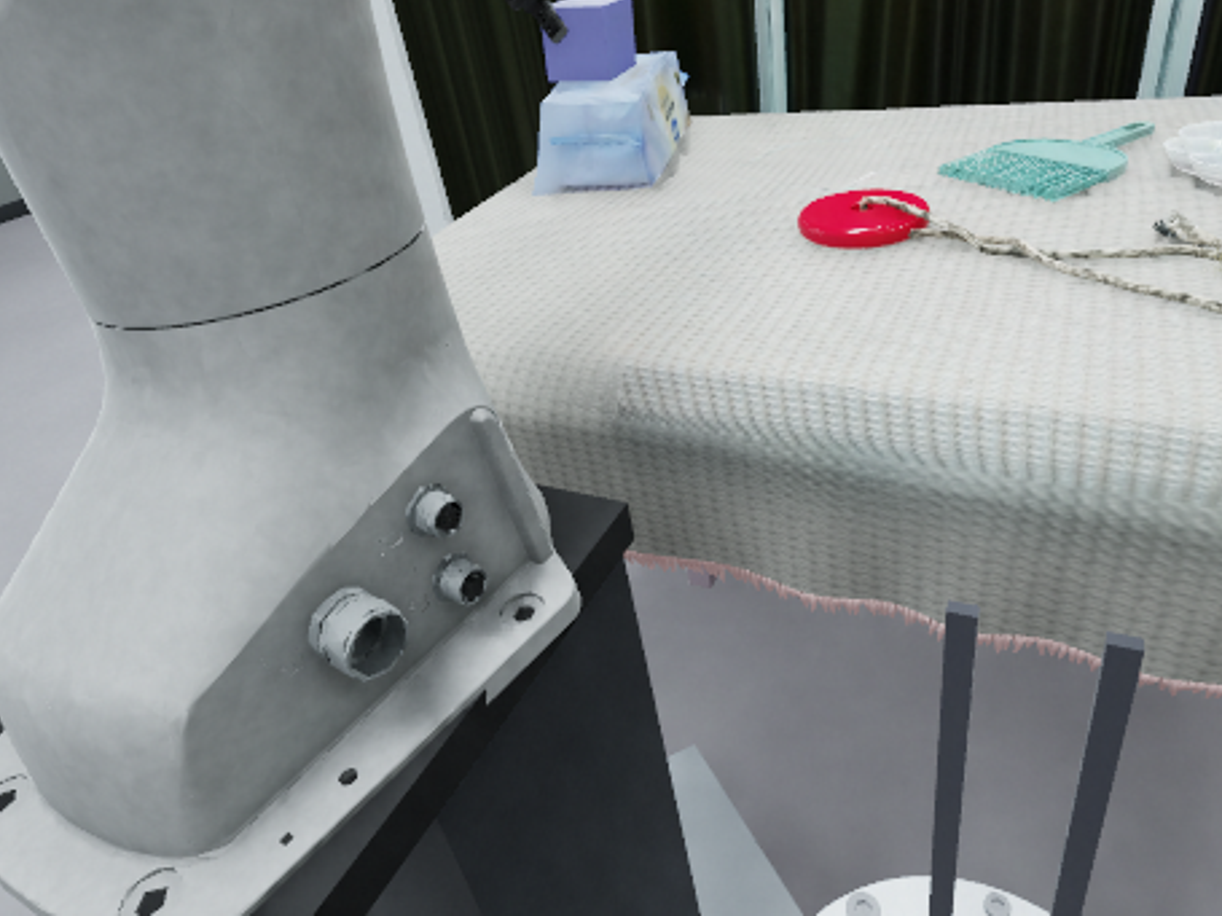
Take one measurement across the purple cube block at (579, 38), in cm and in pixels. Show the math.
Physical size ≈ 9.6 cm
Edge pixels: (543, 41), (633, 36)
Size in the image = √((633 - 543)² + (41 - 36)²) = 90 px
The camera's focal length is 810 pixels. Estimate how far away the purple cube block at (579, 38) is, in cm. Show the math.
Depth = focal length · physical size / size in the image = 810 · 9.6 / 90 = 86.4 cm
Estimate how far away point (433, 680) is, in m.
0.276
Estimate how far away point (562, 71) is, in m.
0.849
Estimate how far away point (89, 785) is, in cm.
22.6
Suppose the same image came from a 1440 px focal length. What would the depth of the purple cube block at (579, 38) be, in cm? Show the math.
Depth = focal length · physical size / size in the image = 1440 · 9.6 / 90 = 153.6 cm
